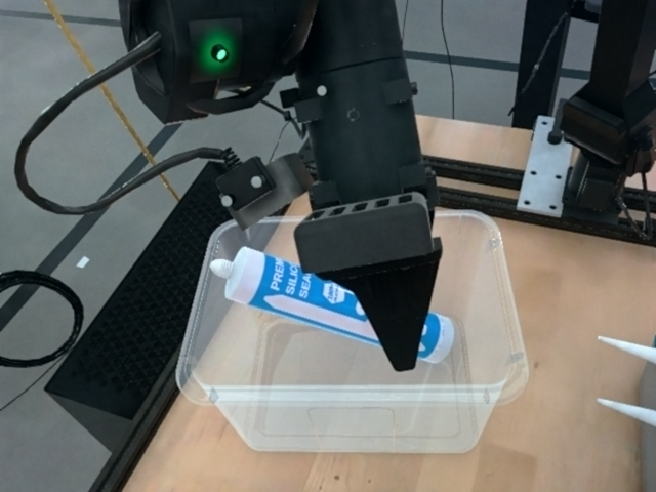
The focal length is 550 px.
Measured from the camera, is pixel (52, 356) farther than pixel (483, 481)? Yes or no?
Yes
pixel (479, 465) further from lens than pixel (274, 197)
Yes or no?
Yes
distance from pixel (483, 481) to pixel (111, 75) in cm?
Looks like 44.0cm.
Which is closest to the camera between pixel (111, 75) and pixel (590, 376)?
Pixel (111, 75) sits closer.
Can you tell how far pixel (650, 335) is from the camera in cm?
About 55.4cm.
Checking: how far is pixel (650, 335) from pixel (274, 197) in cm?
Close to 46.2cm.
